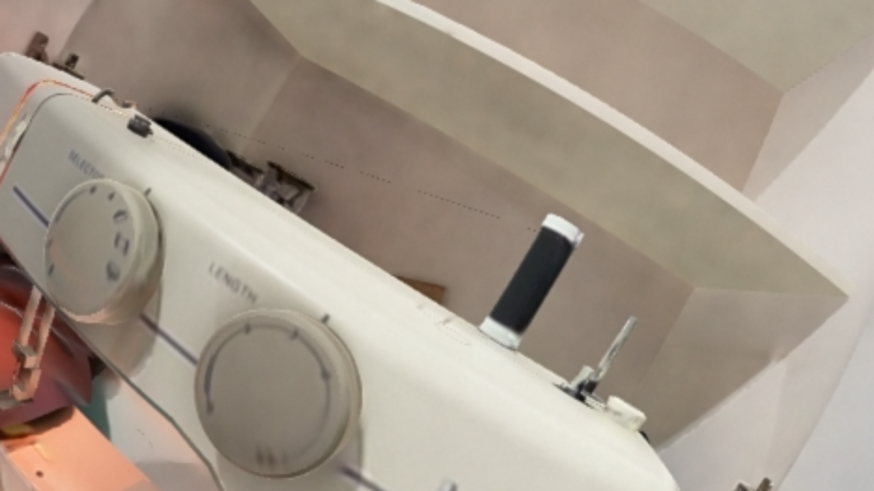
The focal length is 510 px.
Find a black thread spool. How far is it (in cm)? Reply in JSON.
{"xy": [516, 312], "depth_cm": 20.6}
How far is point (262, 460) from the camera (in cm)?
11.2
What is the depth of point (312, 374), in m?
0.11
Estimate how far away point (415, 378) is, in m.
0.13
